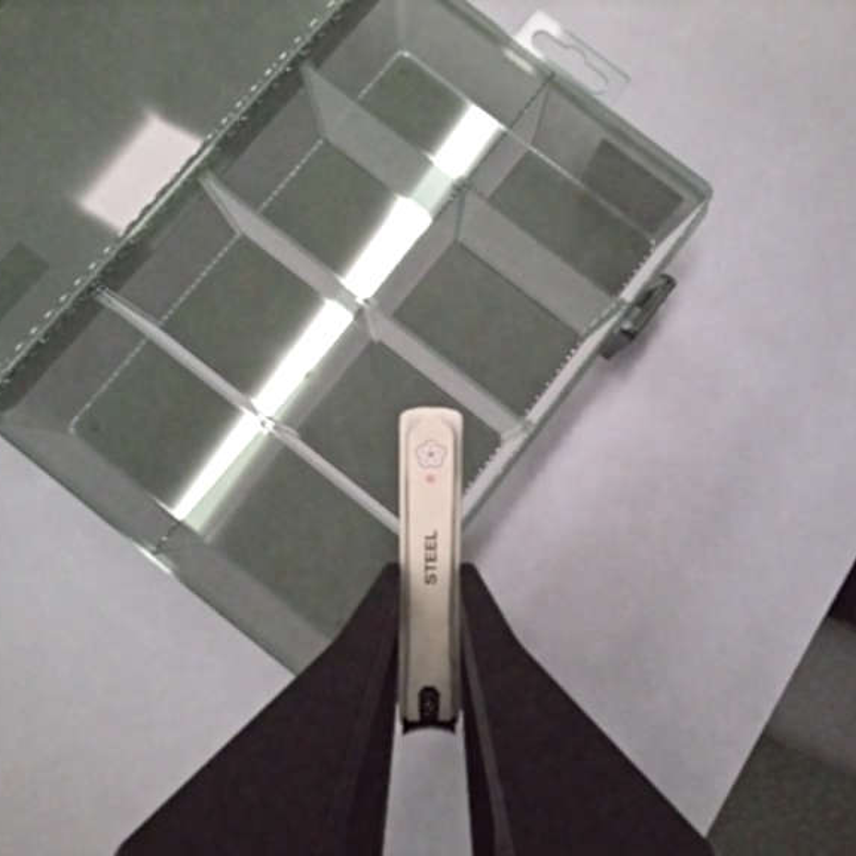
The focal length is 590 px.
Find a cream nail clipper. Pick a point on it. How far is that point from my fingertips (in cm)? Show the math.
Where the fingertips would meet: pixel (430, 583), depth ≈ 13.0 cm
Cream nail clipper: pixel (422, 497), depth ≈ 12.9 cm
Ahead = object depth - fingertip depth = 12.9 - 13.0 = -0.1 cm
Right of the fingertips ≈ -0.2 cm
Down from the fingertips ≈ -1.9 cm
Total distance = √(ahead² + right² + down²) = √((-0.1)² + (-0.2)² + (-1.9)²) = 1.9 cm
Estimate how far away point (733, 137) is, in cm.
23.3
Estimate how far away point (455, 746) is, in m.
0.204
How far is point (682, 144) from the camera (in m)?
0.231
